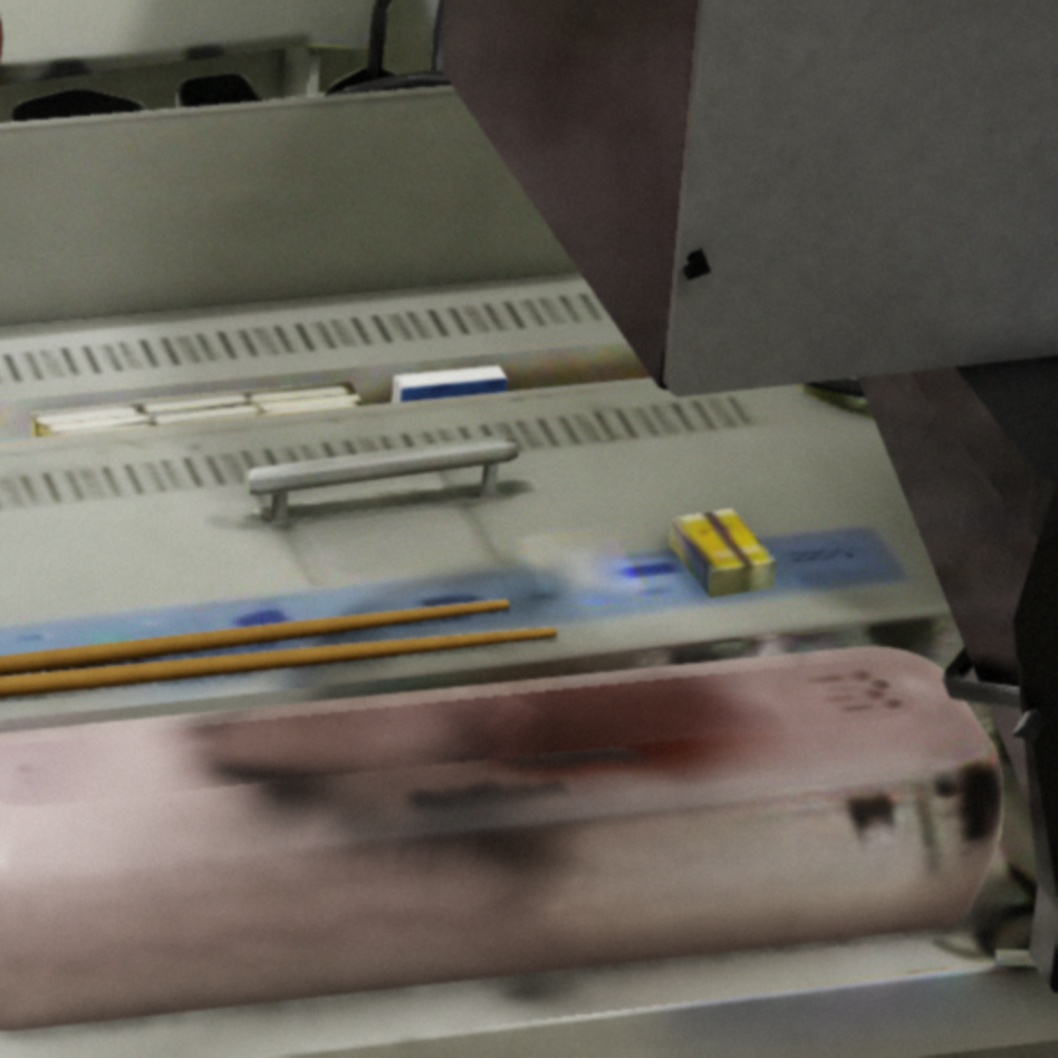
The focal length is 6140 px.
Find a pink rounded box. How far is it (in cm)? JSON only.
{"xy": [566, 872], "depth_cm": 185.7}
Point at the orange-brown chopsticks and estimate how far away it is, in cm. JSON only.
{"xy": [46, 685], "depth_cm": 190.5}
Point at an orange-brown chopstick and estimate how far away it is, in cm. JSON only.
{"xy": [278, 629], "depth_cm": 193.7}
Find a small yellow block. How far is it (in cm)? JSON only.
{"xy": [741, 564], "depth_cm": 197.0}
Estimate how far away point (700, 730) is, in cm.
188.2
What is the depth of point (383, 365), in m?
2.095
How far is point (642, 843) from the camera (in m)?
1.860
